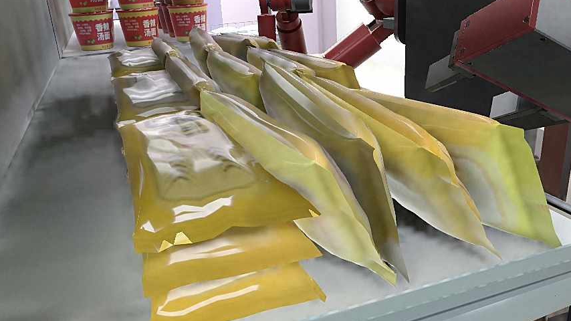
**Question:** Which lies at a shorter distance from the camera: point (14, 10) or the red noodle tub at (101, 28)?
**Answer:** point (14, 10)

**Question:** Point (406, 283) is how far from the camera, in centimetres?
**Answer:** I'd say 28 centimeters.

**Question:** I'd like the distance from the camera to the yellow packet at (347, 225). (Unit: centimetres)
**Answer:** Around 26 centimeters.

